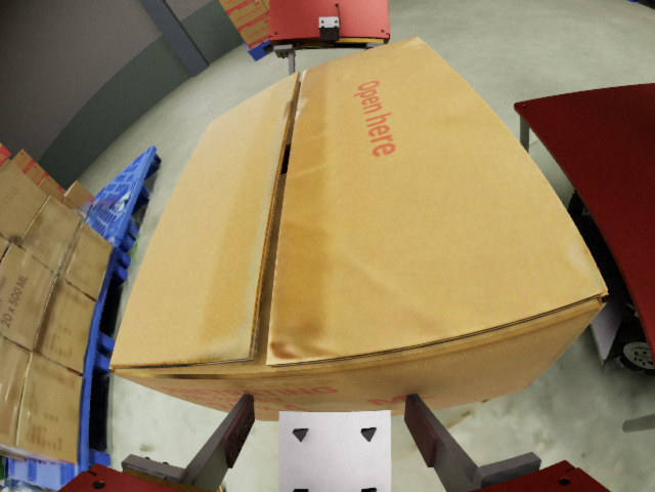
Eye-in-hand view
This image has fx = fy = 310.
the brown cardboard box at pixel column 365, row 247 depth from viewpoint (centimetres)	14
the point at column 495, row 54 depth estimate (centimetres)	103
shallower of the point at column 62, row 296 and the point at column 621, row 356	point at column 621, row 356
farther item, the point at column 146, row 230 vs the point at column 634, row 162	point at column 146, row 230
